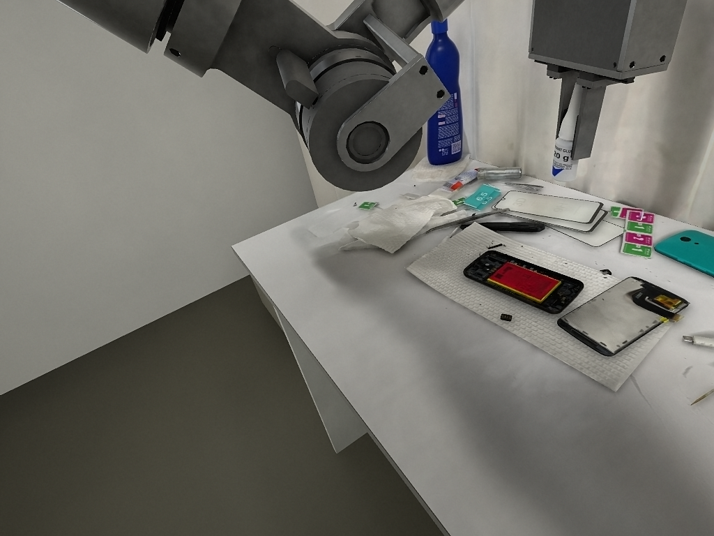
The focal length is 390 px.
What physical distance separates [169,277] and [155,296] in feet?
0.37

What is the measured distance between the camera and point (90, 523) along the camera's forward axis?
1148mm

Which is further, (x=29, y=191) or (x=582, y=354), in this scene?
(x=29, y=191)

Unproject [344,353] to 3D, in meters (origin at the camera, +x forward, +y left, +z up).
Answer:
(0.487, 0.015, -0.106)

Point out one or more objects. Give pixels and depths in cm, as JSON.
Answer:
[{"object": "screen protector", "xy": [610, 230], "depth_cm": 57.7}, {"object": "white glue bottle", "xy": [563, 149], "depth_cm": 44.9}]

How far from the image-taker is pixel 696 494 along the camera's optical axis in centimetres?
30.0

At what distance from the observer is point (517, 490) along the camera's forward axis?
1.070ft

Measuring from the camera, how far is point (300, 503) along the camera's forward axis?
107.6 centimetres

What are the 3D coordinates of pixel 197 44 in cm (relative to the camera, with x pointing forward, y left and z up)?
(23.5, 9.6, 13.4)

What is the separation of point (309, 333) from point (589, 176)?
0.54 metres

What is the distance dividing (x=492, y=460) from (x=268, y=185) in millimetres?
1768

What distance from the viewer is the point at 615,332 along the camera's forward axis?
16.76 inches

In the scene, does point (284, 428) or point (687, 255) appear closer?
point (687, 255)

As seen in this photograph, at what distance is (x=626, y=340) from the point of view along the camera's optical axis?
0.41 m

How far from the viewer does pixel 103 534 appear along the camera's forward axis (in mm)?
1114

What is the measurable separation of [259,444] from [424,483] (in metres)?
1.05

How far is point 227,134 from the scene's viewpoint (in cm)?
173.0

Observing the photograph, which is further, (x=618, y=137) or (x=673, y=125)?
(x=618, y=137)
